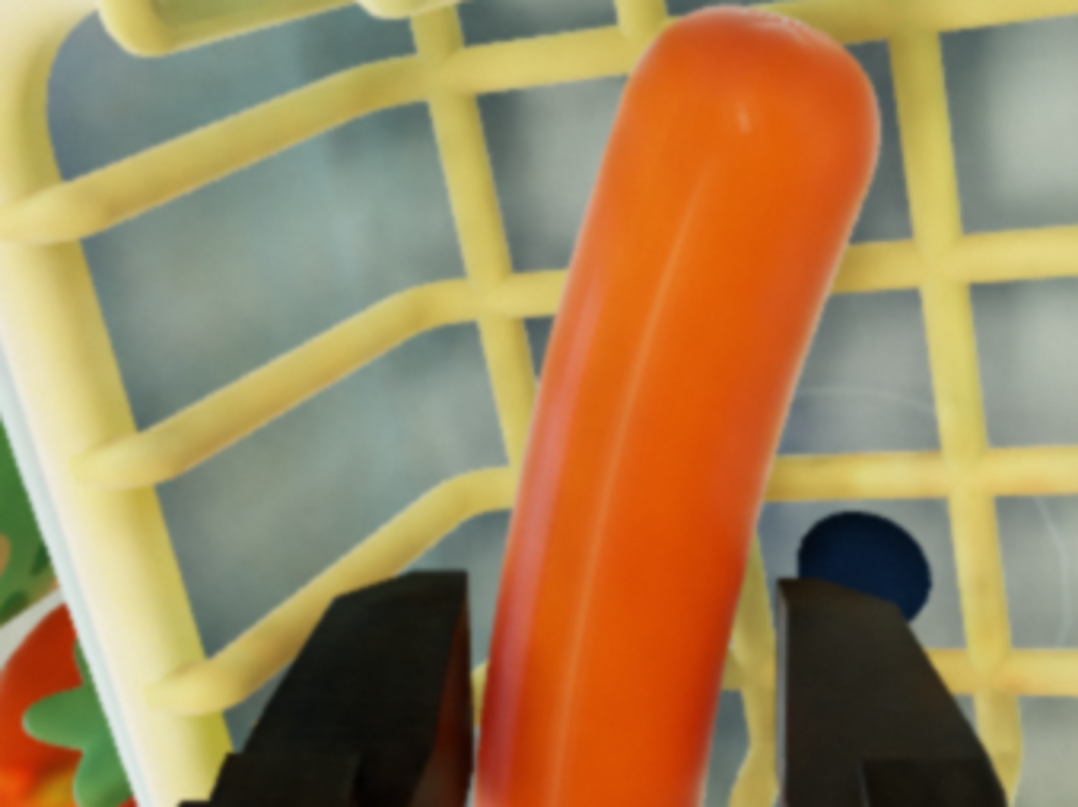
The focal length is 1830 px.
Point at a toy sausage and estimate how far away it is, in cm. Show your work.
Pixel: (663, 297)
Opposite edges: (534, 406), (772, 468)
Size in pixels = √((772 − 534)² + (468 − 406)²) = 246 px
Real size ≈ 2.5 cm
Distance = focal length × real size / size in pixels = 1830 × 2.5 / 246 = 18.6 cm
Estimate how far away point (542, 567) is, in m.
0.187
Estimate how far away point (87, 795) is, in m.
0.230
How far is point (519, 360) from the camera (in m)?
0.213
